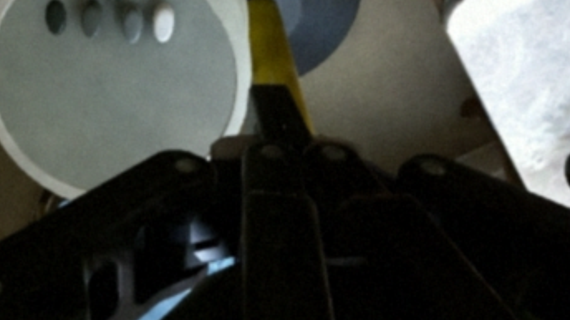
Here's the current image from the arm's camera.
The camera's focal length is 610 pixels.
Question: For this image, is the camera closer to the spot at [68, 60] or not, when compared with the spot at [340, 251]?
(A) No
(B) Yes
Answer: (A)

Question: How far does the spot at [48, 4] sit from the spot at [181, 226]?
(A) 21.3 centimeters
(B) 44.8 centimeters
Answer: (A)

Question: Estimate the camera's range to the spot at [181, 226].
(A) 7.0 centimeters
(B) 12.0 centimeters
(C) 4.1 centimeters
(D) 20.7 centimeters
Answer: (B)

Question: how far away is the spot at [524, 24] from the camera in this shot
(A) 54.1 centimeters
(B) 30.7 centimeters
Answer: (A)

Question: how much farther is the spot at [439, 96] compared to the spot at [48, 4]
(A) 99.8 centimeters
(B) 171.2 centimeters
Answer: (A)

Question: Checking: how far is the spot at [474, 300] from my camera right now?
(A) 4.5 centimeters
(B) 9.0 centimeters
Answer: (B)

